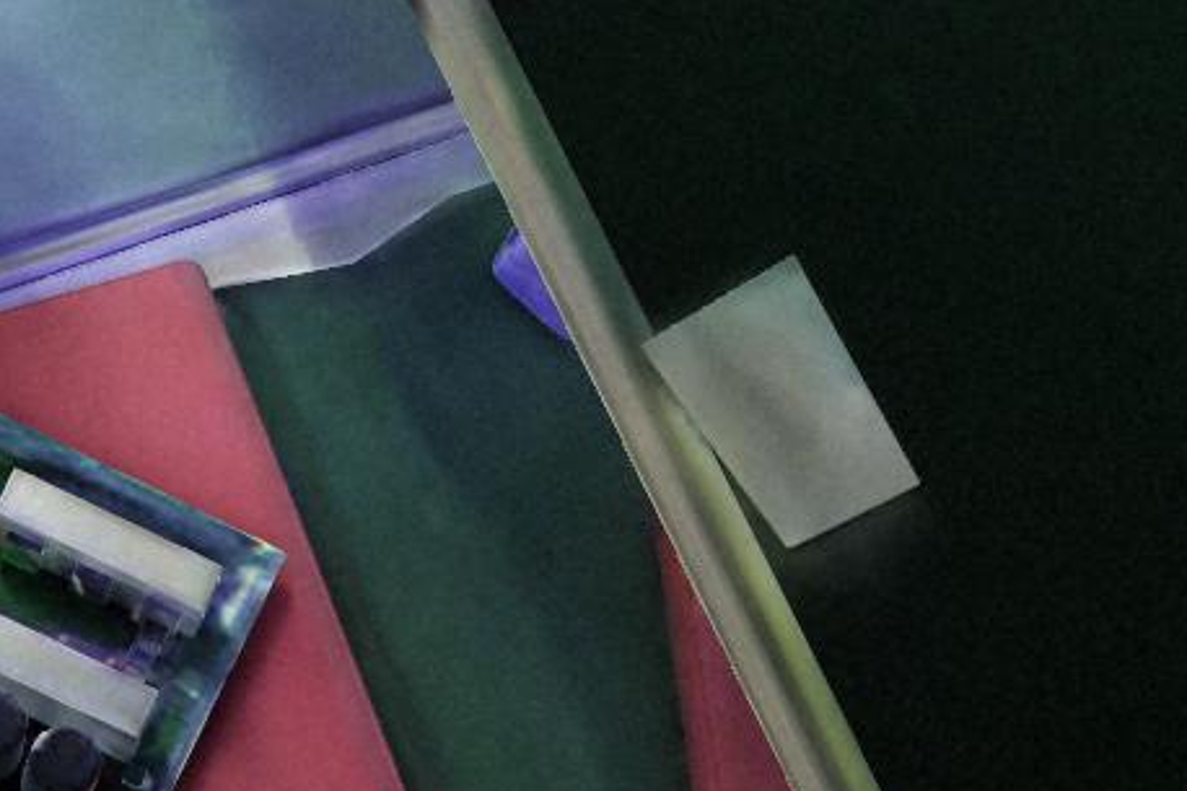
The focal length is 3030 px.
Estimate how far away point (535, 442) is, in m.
1.253
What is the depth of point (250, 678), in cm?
117.5
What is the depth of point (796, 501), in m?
0.931
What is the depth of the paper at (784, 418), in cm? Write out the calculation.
Physical size ≈ 8.0 cm
Edge pixels: (717, 301), (842, 520)
Size in the image = √((842 − 717)² + (520 − 301)²) = 252 px
Depth = focal length × physical size ÷ size in the image = 3030 × 8.0 ÷ 252 = 96.2 cm
